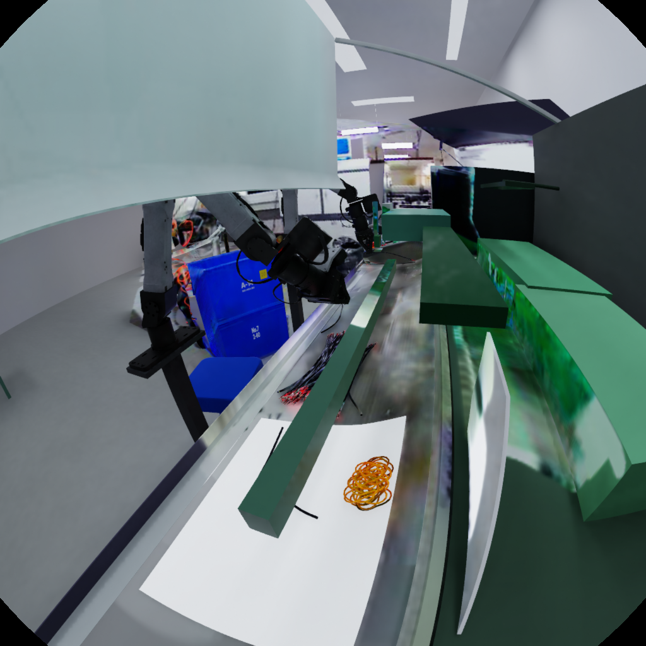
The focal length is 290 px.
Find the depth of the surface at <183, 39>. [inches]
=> 8.1in.
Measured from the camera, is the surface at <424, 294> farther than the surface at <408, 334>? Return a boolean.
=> False
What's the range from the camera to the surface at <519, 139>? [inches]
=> 48.0in.
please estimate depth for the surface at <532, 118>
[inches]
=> 44.2in.
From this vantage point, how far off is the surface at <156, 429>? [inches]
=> 53.9in.
